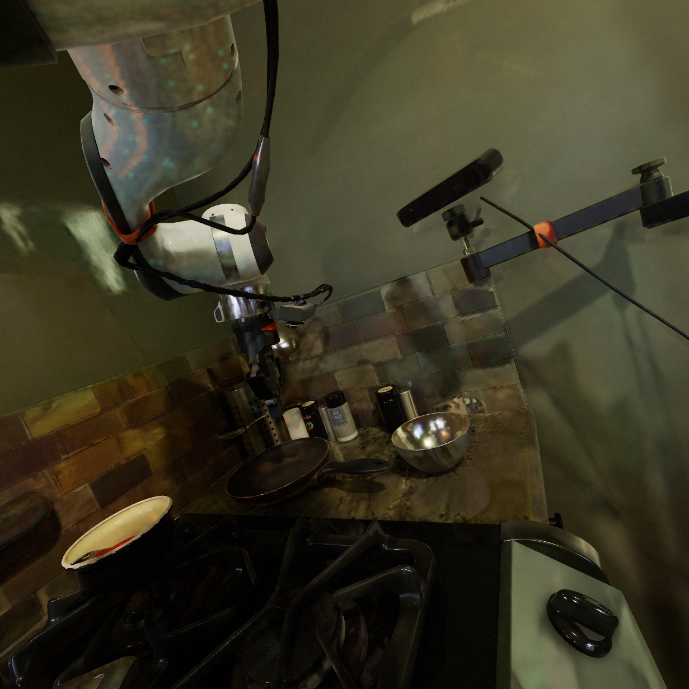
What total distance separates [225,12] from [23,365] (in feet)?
2.04

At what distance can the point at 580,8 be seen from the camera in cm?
47.9

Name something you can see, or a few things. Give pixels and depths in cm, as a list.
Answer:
- dark frying pan (263,481): 68.0 cm
- small steel bowl (420,444): 59.2 cm
- stovetop grate (408,627): 28.1 cm
- stove knob (590,617): 27.9 cm

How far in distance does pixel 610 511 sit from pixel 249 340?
706 millimetres

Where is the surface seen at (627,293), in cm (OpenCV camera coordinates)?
(43.6, -7.9, 54.1)

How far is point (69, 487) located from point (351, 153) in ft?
2.45

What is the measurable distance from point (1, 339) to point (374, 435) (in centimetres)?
65.4

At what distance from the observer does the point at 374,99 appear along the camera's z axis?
61.7 cm

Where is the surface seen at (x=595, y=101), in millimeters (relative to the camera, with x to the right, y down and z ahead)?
(359, -348, 497)

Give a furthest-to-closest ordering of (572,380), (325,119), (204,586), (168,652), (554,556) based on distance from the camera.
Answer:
(325,119)
(572,380)
(204,586)
(554,556)
(168,652)

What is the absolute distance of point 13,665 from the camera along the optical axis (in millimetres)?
350

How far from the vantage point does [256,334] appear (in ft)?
1.85

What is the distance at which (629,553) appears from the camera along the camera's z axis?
0.64 metres

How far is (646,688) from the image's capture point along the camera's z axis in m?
0.26

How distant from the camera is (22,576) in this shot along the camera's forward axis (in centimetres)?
47.7

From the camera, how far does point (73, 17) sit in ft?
0.38

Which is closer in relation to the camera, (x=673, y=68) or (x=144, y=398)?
(x=673, y=68)

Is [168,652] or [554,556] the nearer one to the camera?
[168,652]
